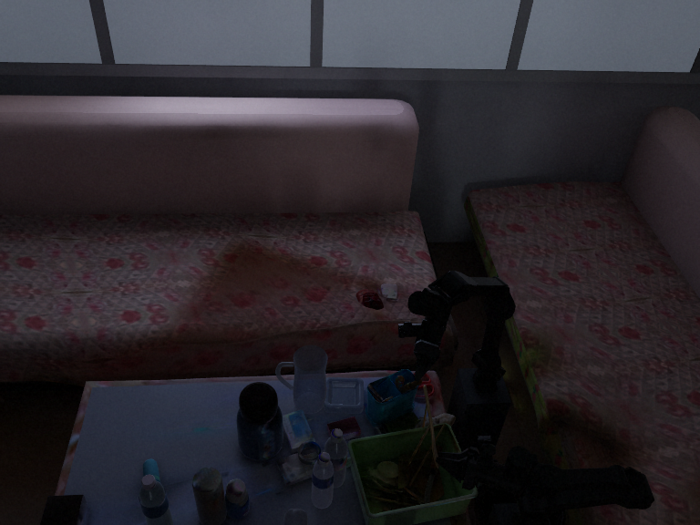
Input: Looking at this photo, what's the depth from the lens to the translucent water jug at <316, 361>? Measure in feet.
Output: 6.5ft
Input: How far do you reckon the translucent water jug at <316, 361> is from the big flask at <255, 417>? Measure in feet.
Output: 1.0ft
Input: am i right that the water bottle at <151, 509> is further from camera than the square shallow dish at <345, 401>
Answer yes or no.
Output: no
